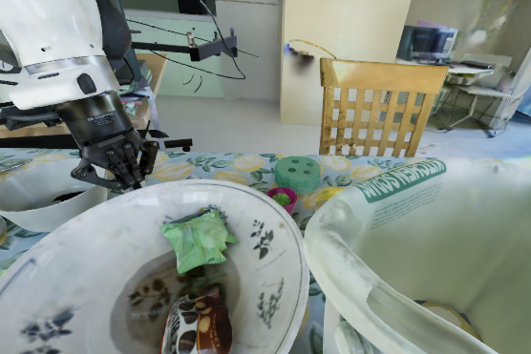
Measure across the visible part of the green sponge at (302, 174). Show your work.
Actual size ≈ 9.5 cm
Edges: (275, 173), (319, 176)
Size in the image = √((319 − 275)² + (176 − 173)²) = 44 px
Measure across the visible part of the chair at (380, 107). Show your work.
Actual size ≈ 37.1 cm
Edges: (322, 106), (430, 109)
Size in the image = √((430 − 322)² + (109 − 106)²) = 108 px
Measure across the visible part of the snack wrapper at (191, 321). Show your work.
Actual size ≈ 7.3 cm
Edges: (165, 321), (230, 321)
Size in the image = 230 − 165 = 65 px
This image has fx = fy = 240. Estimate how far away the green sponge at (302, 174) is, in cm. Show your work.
Depth = focal length × actual size ÷ size in the image = 240 × 9.5 ÷ 44 = 51.8 cm
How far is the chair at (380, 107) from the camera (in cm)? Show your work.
Depth = focal length × actual size ÷ size in the image = 240 × 37.1 ÷ 108 = 82.4 cm
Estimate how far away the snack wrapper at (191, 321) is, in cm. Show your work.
Depth = focal length × actual size ÷ size in the image = 240 × 7.3 ÷ 65 = 27.0 cm
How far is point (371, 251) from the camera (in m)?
0.229
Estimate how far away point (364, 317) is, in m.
0.102
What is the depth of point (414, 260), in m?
0.279
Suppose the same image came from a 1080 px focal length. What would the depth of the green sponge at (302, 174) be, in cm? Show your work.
Depth = focal length × actual size ÷ size in the image = 1080 × 9.5 ÷ 44 = 233.2 cm
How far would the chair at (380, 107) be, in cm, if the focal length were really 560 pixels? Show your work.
Depth = focal length × actual size ÷ size in the image = 560 × 37.1 ÷ 108 = 192.4 cm
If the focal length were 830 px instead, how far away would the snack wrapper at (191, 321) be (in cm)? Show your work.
Depth = focal length × actual size ÷ size in the image = 830 × 7.3 ÷ 65 = 93.2 cm
